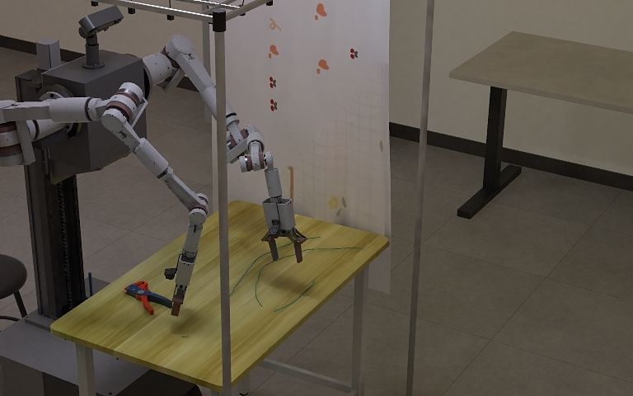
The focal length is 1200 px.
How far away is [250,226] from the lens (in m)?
3.988

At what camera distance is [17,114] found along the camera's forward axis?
3267mm

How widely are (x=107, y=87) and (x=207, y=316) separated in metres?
0.736

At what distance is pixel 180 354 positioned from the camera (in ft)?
10.745

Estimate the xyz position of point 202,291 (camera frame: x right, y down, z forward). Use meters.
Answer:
(-0.340, 0.279, 3.589)

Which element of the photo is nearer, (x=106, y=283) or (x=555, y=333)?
(x=106, y=283)

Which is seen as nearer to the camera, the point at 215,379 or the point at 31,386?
the point at 215,379

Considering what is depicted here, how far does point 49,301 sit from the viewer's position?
3.989m

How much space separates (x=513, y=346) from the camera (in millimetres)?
4726

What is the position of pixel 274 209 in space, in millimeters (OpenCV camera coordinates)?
(-120, 34, 3468)

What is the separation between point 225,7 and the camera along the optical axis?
2709mm

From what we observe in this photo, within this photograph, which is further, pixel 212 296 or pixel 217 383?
pixel 212 296

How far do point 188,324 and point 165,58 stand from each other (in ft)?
3.021

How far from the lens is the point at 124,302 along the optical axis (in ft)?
11.565

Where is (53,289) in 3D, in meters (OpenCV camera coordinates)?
(-0.862, 0.302, 3.955)

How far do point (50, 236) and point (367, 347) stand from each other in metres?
1.417

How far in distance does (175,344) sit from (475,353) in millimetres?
1696

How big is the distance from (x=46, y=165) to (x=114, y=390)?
0.729 m

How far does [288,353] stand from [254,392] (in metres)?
0.291

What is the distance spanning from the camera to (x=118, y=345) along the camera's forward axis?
3.313 meters

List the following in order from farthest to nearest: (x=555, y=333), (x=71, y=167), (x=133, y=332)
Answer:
(x=555, y=333)
(x=71, y=167)
(x=133, y=332)

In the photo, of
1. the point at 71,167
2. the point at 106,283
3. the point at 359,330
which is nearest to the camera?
the point at 71,167

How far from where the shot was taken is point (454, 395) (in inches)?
173.72
